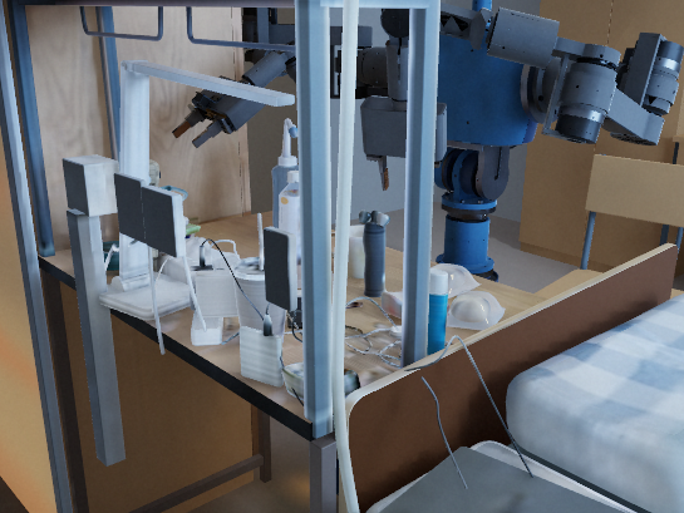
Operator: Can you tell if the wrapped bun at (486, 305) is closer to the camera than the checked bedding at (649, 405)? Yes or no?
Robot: No.
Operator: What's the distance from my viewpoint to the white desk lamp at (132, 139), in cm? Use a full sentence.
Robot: The camera's distance to the white desk lamp at (132, 139) comes out to 112.6 centimetres.
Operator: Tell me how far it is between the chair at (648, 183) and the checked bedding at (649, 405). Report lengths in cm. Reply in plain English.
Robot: Straight-line distance, the chair at (648, 183) to the checked bedding at (649, 405): 138.9 centimetres.
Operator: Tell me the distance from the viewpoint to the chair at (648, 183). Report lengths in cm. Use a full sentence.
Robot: The distance from the camera to the chair at (648, 183) is 216.0 centimetres.
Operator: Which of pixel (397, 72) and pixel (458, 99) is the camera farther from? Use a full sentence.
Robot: Of pixel (397, 72) and pixel (458, 99), the more distant from the viewpoint is pixel (458, 99).
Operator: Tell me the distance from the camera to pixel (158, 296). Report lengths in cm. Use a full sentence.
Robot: Along the camera's viewing axis, pixel (158, 296) is 119.4 centimetres out.
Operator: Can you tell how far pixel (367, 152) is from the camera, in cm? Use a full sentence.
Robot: Seen from the camera, pixel (367, 152) lies at a depth of 122.4 centimetres.
